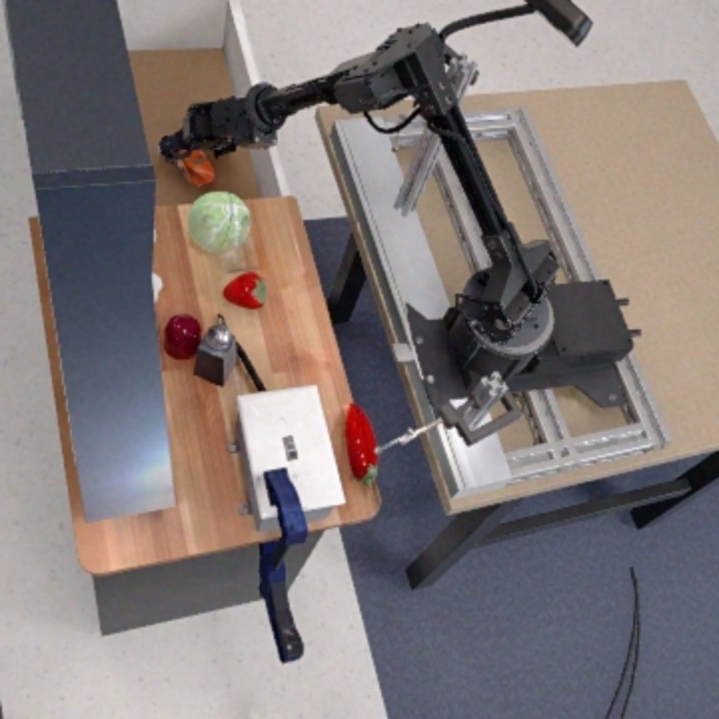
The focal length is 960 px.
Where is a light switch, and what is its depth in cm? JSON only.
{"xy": [264, 416], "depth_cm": 90.6}
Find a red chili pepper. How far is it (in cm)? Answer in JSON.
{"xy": [364, 434], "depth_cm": 96.1}
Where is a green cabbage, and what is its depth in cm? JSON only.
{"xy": [206, 214], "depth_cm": 99.9}
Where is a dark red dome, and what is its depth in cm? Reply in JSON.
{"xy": [178, 344], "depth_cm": 95.5}
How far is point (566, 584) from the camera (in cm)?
154.8
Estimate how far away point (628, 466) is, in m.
1.07
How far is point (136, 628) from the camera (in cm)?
135.0
